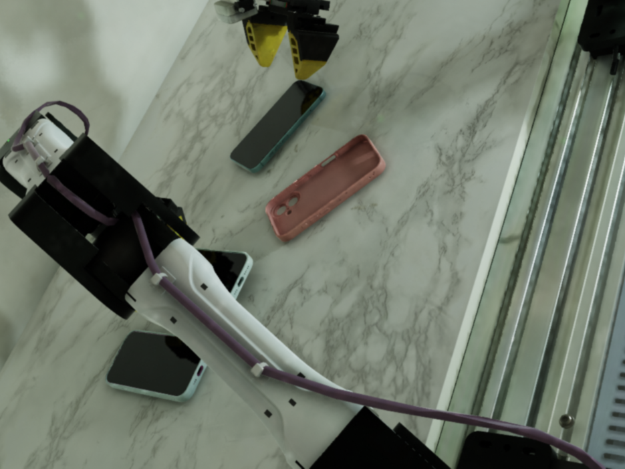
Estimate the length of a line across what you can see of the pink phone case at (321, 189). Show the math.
Real size ~ 15.3 cm
Endpoints: (272, 226), (376, 149)
Apparent size = sqrt((376 - 272)**2 + (226 - 149)**2) = 129 px
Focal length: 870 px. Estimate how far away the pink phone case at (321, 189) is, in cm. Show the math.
Depth = focal length * real size / apparent size = 870 * 15.3 / 129 = 103.2 cm
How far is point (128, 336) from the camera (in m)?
1.071
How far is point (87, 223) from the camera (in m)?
0.706
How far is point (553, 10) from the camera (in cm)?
96.3
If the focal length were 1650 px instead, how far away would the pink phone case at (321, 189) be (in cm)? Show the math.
Depth = focal length * real size / apparent size = 1650 * 15.3 / 129 = 195.7 cm
